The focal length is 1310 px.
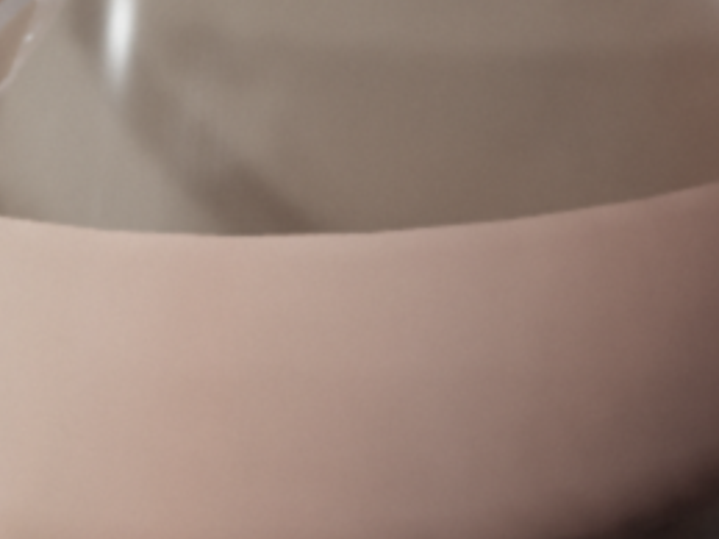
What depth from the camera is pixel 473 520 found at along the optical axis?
2.98 inches

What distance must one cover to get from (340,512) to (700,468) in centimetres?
2.2

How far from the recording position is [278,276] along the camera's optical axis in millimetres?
72

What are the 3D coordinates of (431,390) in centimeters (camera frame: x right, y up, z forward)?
(0.4, -0.7, 7.4)

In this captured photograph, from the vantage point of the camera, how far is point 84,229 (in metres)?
0.07

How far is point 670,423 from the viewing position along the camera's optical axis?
0.257ft

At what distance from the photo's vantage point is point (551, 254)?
73mm

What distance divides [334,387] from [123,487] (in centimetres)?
1.4

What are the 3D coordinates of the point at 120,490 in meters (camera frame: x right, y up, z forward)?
(-0.014, -0.013, 0.077)

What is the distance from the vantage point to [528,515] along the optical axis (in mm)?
76

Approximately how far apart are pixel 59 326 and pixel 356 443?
0.02 metres

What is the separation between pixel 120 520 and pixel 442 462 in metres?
0.02

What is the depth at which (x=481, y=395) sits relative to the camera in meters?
0.07

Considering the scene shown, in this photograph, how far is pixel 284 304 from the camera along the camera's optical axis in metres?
0.07

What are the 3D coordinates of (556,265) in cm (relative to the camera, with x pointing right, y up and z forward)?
(1.1, 0.0, 7.3)

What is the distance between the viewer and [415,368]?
7.3 centimetres
